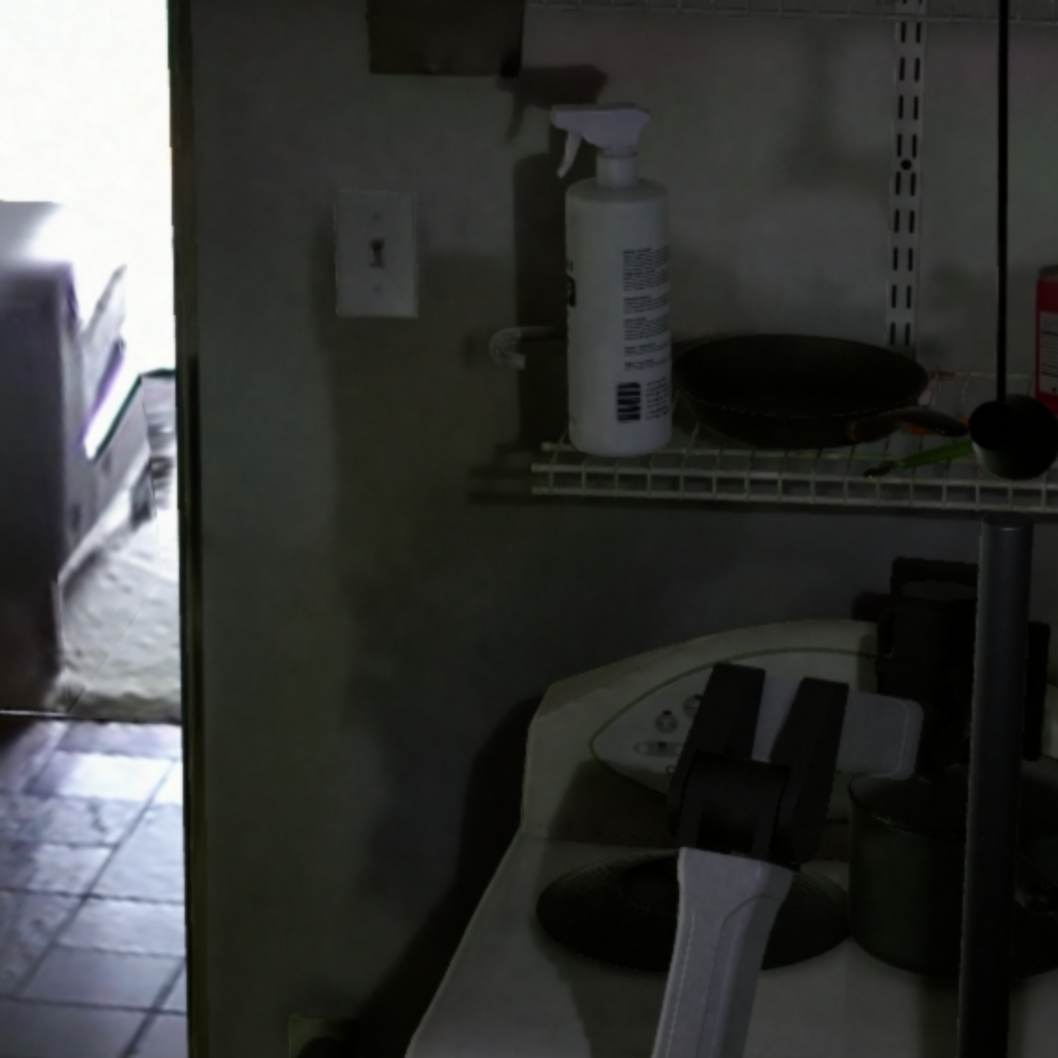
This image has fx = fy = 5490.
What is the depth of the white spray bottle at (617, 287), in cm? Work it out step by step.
Physical span ~ 24.2 cm
Edges: (616, 145), (620, 457)
Span in the image = sqrt((620 - 616)**2 + (457 - 145)**2) = 312 px
Distance from the camera = focal length * physical span / span in the image = 5490 * 24.2 / 312 = 425.8 cm
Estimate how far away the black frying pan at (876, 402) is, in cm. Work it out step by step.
Physical span ~ 19.9 cm
Edges: (679, 391), (921, 391)
Span in the image = 921 - 679 = 242 px
Distance from the camera = focal length * physical span / span in the image = 5490 * 19.9 / 242 = 451.5 cm
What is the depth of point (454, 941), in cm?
472.3
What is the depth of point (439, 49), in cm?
447.0
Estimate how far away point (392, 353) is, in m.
4.57
